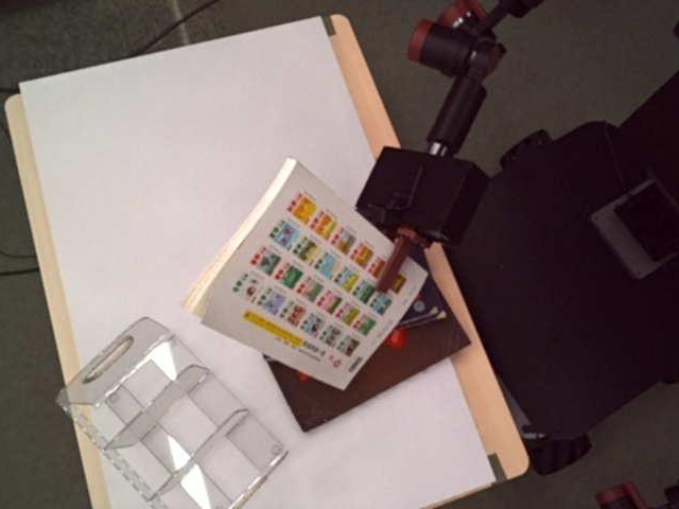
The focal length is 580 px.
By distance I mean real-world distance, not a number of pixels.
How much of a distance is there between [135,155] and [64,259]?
7.53 inches

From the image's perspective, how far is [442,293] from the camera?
890mm

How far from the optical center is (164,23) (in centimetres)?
175.6

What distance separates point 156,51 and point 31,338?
0.901 meters

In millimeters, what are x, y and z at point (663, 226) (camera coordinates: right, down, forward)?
(675, -59, 1242)

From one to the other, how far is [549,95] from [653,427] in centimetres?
96.8

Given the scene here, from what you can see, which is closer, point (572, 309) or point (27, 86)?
point (27, 86)

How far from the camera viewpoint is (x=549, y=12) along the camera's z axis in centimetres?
186.0

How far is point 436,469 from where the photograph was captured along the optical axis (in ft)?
2.605

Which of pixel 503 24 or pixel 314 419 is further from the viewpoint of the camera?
pixel 503 24

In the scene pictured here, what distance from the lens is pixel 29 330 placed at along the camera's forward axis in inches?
57.79

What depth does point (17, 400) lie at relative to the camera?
1.418m

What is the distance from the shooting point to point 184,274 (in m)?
0.846

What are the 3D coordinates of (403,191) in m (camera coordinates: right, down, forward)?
(0.076, -0.075, 0.691)

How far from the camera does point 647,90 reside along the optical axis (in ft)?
5.908

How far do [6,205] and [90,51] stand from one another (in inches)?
20.63

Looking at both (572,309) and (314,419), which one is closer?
(314,419)
